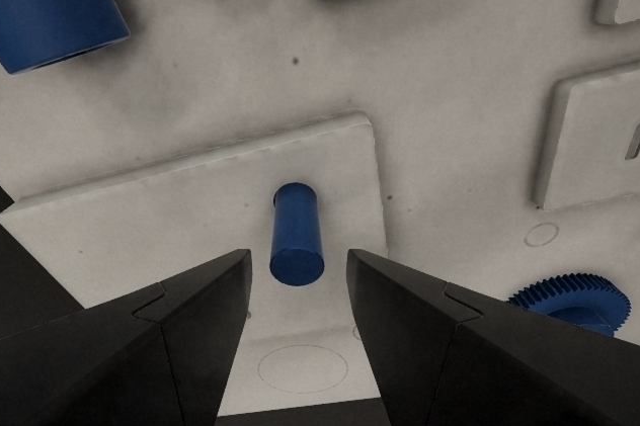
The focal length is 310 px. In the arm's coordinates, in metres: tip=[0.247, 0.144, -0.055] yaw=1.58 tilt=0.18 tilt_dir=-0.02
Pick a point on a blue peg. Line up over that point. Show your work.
Blue peg: at (300, 200)
Going straight down, the gripper lands at: (297, 186)
Gap right in the picture ≈ 0.001 m
Gap up in the picture ≈ 0.009 m (measured in the arm's xy plane; from this camera angle, the point appears below the landing spot)
Picture right, in the arm's axes = (cos(yaw), sin(yaw)) = (cos(1.58), sin(1.58)) = (-0.009, 1.000)
Picture up, in the arm's axes = (-sin(yaw), cos(yaw)) = (-1.000, -0.009)
Move = gap right × picture right + gap up × picture up = 0.001 × (-0.009, 1.000) + 0.009 × (-1.000, -0.009) = (-0.009, 0.001) m
Target = tip + move = (0.247, 0.144) + (-0.009, 0.001) = (0.238, 0.145) m
Length of the move = √((-0.009)² + 0.001²) = 0.009 m
Lined up before moving (within 0.02 m)? 0.009 < 0.02, so yes
